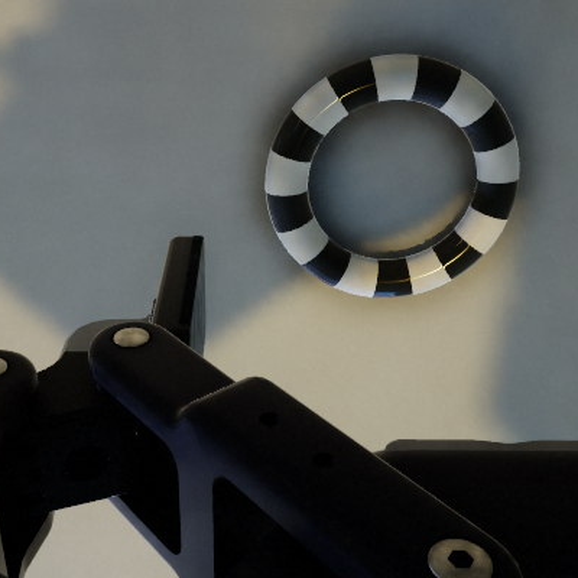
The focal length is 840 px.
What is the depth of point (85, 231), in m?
0.210
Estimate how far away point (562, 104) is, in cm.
20.0
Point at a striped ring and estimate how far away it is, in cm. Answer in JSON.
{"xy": [460, 243], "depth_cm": 20.7}
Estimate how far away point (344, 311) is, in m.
0.223
